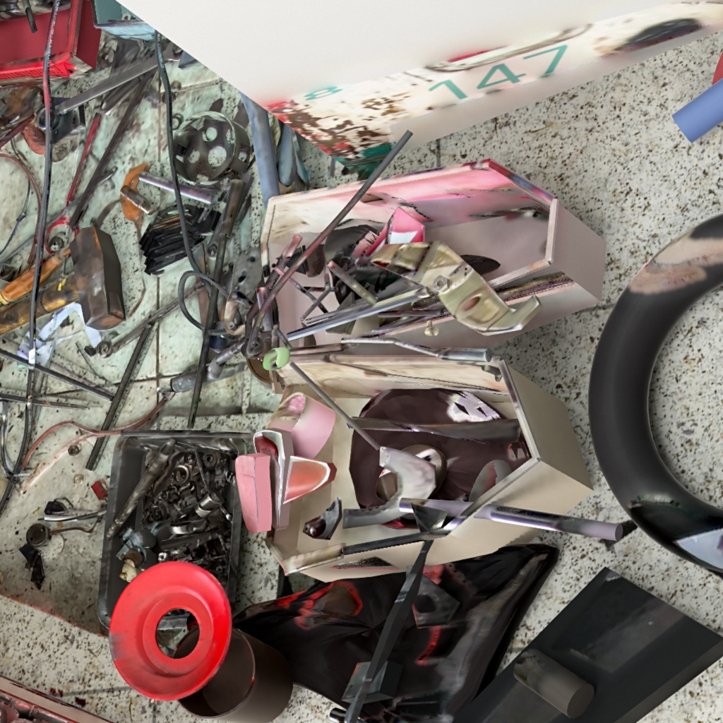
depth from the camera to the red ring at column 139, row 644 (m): 2.99
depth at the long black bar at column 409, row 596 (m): 2.90
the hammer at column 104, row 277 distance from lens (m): 3.32
